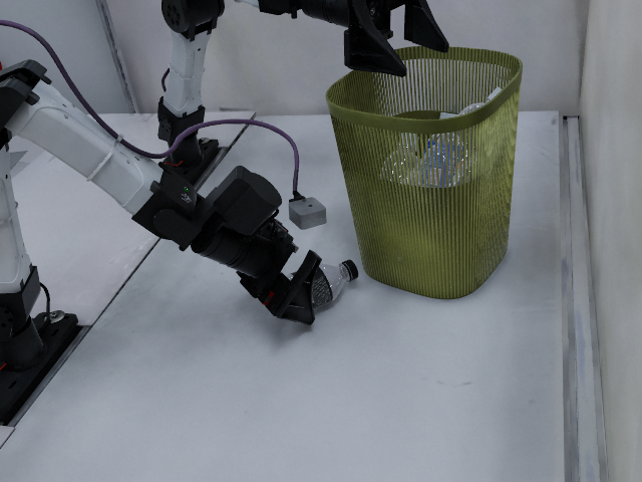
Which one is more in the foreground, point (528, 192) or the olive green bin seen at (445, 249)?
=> Of point (528, 192) and the olive green bin seen at (445, 249), nearest the camera position is the olive green bin seen at (445, 249).
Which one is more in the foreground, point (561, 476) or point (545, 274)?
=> Of point (561, 476) and point (545, 274), nearest the camera position is point (561, 476).
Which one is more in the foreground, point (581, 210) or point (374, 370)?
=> Of point (581, 210) and point (374, 370), nearest the camera position is point (374, 370).
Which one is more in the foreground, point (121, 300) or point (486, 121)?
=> Of point (121, 300) and point (486, 121), nearest the camera position is point (486, 121).
